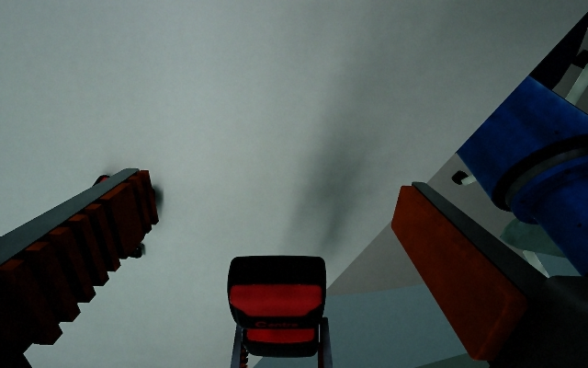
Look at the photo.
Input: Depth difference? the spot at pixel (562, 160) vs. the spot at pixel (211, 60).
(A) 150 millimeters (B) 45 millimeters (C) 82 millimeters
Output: A
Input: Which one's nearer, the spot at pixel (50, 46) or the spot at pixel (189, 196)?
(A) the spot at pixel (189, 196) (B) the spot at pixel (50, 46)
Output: B
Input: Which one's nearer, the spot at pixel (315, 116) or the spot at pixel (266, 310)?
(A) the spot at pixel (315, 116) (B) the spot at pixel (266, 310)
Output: B
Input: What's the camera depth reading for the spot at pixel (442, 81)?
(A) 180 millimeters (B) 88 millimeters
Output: A
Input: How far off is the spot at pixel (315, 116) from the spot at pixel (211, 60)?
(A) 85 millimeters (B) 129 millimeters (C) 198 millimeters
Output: A
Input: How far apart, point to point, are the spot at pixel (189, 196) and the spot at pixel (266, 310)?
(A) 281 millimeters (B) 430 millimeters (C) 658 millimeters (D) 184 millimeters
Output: D
